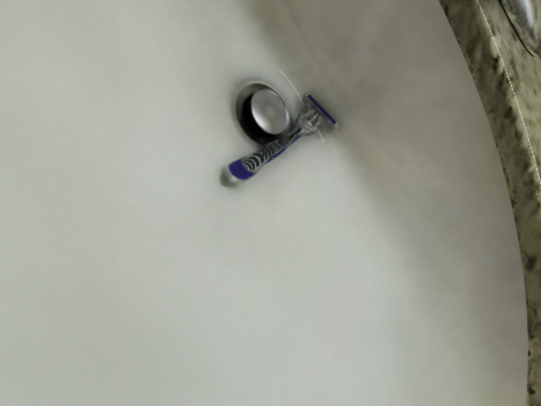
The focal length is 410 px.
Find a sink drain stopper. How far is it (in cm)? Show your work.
Location: (262, 120)
Edges: (266, 90), (266, 134)
Span in pixels = 134 - 90 = 44 px
True span: about 3.6 cm
Distance from the camera = focal length * true span / span in pixels = 410 * 3.6 / 44 = 33.5 cm
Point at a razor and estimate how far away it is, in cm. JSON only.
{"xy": [264, 154], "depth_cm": 30.5}
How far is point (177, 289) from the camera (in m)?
0.235
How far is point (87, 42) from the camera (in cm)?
23.7
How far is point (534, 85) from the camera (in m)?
0.293
